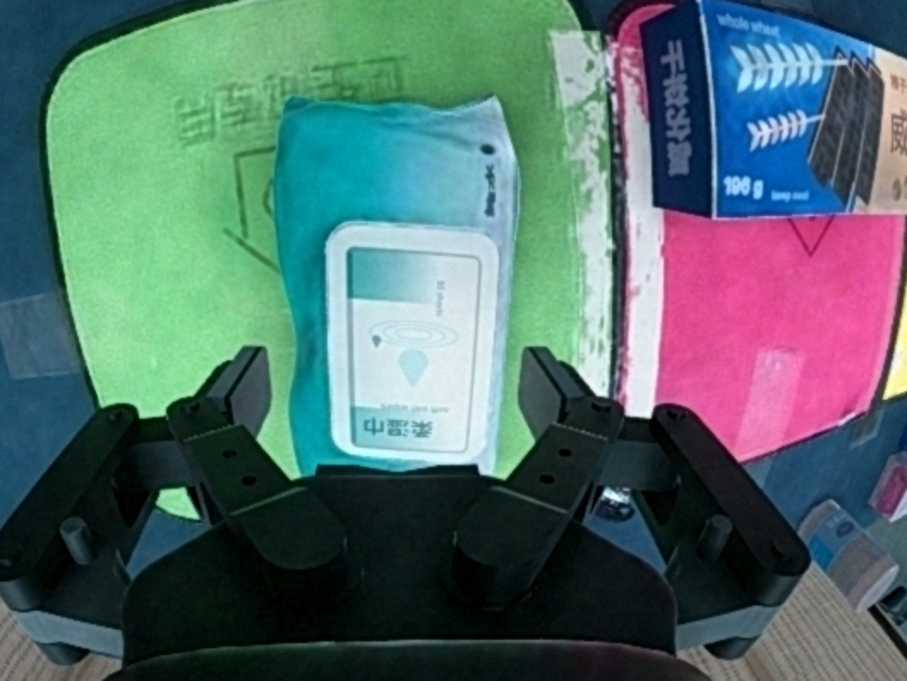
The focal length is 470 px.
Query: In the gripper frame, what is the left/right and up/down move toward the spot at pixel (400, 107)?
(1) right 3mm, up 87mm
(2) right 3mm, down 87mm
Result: (1)
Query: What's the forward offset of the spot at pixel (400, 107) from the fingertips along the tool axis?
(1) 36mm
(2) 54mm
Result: (2)
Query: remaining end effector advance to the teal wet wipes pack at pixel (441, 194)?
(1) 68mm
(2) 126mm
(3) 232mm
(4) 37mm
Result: (4)
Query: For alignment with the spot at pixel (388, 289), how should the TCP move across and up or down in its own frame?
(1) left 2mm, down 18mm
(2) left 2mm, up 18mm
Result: (2)
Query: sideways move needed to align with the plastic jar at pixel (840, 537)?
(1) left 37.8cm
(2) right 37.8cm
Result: (2)
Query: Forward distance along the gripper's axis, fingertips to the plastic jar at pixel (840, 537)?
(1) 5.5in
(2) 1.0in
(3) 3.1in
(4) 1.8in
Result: (2)
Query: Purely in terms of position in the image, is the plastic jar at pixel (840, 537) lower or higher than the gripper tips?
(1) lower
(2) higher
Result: (1)
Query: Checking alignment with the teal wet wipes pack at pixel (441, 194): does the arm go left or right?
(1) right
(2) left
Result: (1)
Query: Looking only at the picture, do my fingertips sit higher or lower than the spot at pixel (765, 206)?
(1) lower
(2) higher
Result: (1)
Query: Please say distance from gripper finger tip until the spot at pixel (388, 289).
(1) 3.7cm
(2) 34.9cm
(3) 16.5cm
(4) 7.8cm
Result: (1)
